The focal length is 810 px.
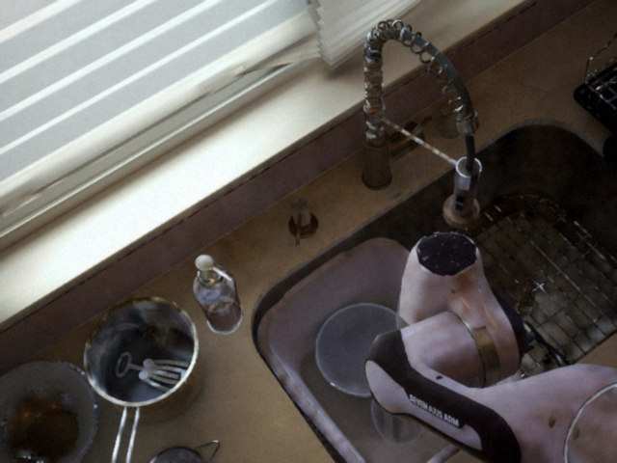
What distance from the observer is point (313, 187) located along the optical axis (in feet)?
4.755

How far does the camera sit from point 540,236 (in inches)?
64.47

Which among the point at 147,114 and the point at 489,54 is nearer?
the point at 147,114

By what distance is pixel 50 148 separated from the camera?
110.5 centimetres

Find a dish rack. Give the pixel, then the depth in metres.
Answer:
[595, 97], 1.454 metres

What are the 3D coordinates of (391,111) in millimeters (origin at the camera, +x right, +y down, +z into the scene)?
(149, -215, 1450)

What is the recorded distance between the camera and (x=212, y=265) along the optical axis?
1170 millimetres

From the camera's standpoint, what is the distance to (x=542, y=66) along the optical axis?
153.7 centimetres

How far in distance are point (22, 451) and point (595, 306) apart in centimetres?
103.6

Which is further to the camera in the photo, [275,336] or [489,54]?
[489,54]

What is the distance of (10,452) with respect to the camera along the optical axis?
4.083ft

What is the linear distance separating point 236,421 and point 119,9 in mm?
632

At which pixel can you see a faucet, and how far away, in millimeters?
(455, 212), 1180 millimeters

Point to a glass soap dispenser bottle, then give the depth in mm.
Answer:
(220, 313), 1252 mm

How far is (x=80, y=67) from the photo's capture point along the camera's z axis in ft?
3.388

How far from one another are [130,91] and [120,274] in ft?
1.088

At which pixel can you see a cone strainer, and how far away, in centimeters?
(191, 457), 120.1 centimeters

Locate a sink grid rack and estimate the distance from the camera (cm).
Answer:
(529, 212), 165.3 cm

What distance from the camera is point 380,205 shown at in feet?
4.650

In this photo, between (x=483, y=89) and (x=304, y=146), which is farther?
(x=483, y=89)

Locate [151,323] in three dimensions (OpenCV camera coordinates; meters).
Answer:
(-0.256, 0.150, 1.321)

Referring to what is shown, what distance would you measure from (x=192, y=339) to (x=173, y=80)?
1.378ft

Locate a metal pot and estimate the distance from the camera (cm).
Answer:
[174,329], 132.4 cm
